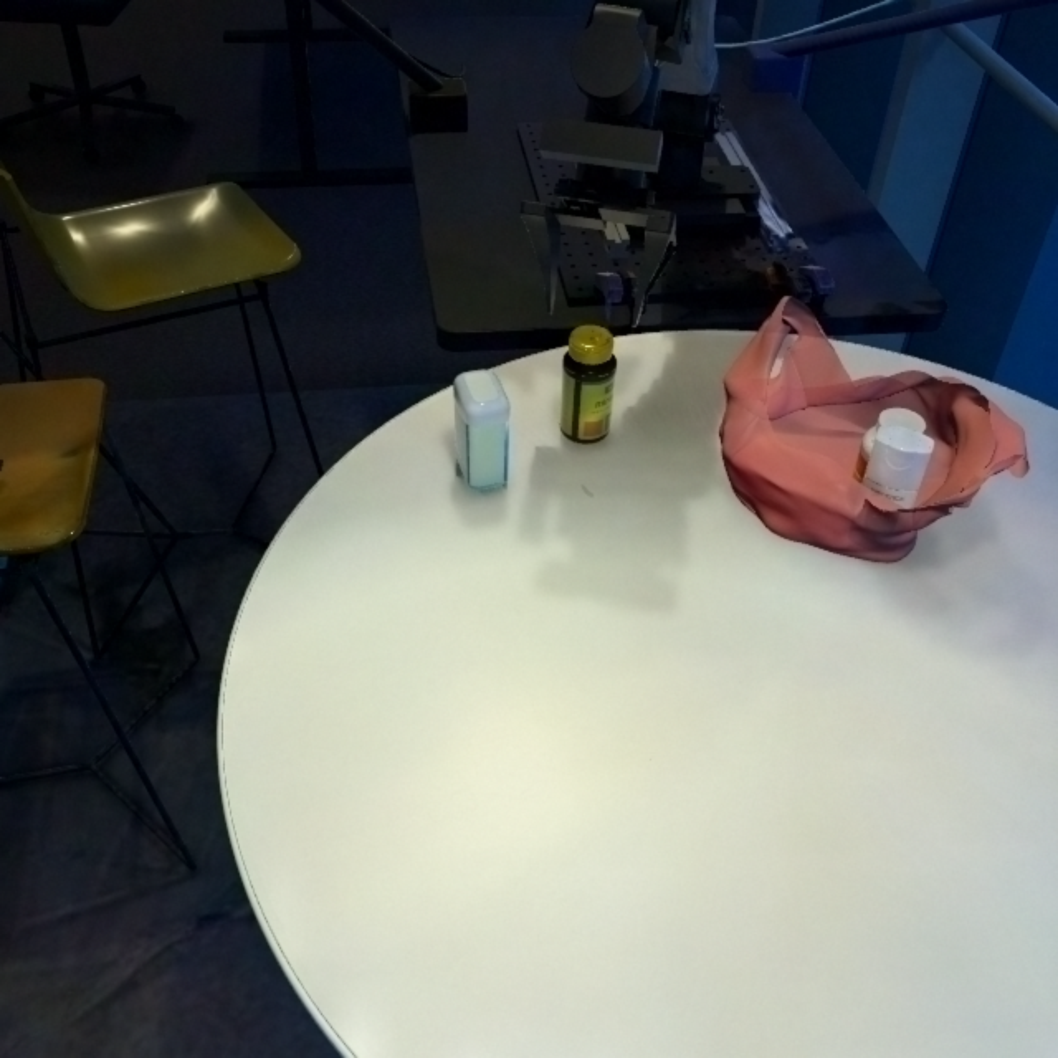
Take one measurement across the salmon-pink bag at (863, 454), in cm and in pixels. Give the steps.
Real size ≈ 24.1 cm
Opposite edges: (724, 386), (968, 506)
Size in the image = √((968 − 724)² + (506 − 386)²) = 272 px
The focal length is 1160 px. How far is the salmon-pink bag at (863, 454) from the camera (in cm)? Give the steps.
Distance = focal length × real size / size in the image = 1160 × 24.1 / 272 = 102.8 cm
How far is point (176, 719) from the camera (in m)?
2.177
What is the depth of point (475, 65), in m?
1.804
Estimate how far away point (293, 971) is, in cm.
73.4
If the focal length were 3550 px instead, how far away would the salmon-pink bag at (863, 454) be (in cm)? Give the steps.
Distance = focal length × real size / size in the image = 3550 × 24.1 / 272 = 314.5 cm
